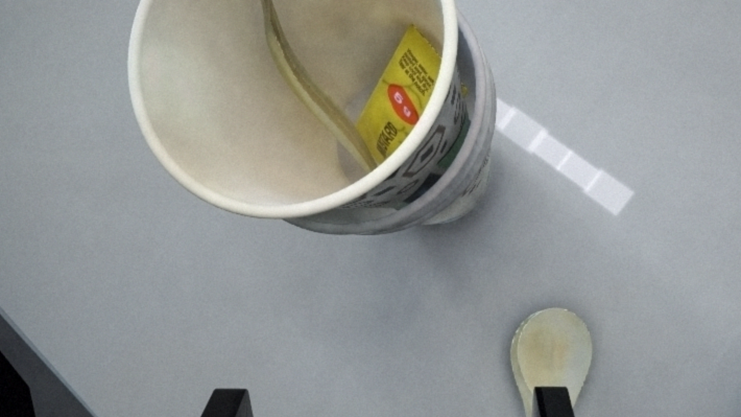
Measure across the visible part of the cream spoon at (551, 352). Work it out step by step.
Physical span ≈ 3.6 cm
Edges: (517, 343), (590, 364)
Span in pixels = √((590 − 517)² + (364 − 343)²) = 76 px
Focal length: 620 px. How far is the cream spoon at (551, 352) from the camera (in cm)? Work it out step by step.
Distance = focal length × physical span / span in pixels = 620 × 3.6 / 76 = 29.4 cm
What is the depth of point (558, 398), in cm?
12.6
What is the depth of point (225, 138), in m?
0.192
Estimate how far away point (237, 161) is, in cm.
18.9
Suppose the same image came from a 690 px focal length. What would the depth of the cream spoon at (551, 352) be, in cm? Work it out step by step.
Distance = focal length × physical span / span in pixels = 690 × 3.6 / 76 = 32.7 cm
